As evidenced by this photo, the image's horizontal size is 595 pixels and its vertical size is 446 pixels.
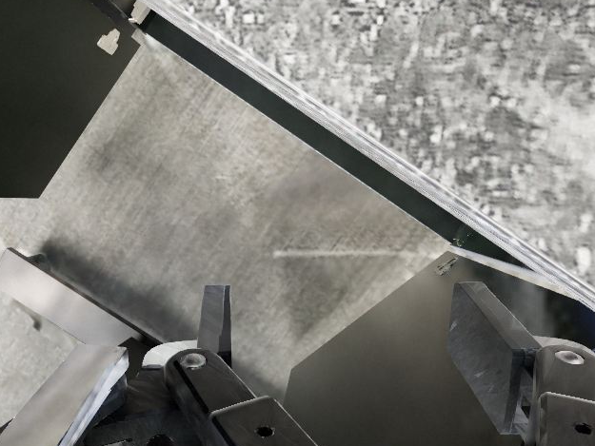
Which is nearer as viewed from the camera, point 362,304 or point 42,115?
point 42,115

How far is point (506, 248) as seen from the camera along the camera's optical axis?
0.24m

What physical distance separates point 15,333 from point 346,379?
28.08 inches

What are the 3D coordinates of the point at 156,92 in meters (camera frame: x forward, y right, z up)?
(1.085, -0.253, 0.234)

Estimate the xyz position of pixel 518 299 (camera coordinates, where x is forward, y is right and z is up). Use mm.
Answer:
(555, 191, -67)

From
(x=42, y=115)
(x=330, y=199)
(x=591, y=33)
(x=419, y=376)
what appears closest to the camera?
(x=591, y=33)

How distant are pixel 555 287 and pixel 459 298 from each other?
3.215 ft

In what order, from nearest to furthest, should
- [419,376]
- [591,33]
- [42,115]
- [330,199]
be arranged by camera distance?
[591,33], [419,376], [42,115], [330,199]

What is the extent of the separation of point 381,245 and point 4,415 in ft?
2.54

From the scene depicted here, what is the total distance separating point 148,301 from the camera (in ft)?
3.60

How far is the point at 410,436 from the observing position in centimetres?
45.1

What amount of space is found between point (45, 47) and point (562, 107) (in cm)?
68.2

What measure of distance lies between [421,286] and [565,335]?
17.21 inches

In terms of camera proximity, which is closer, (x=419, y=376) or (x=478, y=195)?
(x=478, y=195)

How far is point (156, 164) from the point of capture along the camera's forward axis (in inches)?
42.85

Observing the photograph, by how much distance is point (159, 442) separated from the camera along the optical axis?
4.64 inches

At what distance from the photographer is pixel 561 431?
0.314 ft

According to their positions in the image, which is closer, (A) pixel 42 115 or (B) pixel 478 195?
(B) pixel 478 195

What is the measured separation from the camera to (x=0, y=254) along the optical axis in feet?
3.63

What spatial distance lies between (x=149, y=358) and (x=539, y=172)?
0.474 feet

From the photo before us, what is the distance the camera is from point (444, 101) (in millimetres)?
211

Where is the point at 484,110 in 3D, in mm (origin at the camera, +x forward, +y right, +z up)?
(210, 61, 37)

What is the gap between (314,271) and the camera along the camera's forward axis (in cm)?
108.0
